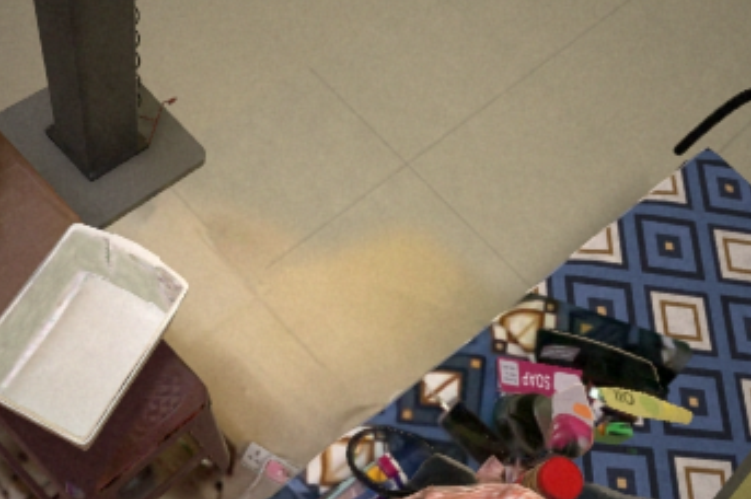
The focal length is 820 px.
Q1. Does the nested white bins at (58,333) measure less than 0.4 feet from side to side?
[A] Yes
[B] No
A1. B

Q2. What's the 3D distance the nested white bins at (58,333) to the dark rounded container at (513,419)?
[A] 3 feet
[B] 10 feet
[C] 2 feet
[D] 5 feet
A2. A

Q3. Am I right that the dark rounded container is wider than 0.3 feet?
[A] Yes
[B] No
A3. A

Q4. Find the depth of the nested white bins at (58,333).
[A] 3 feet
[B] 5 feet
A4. B

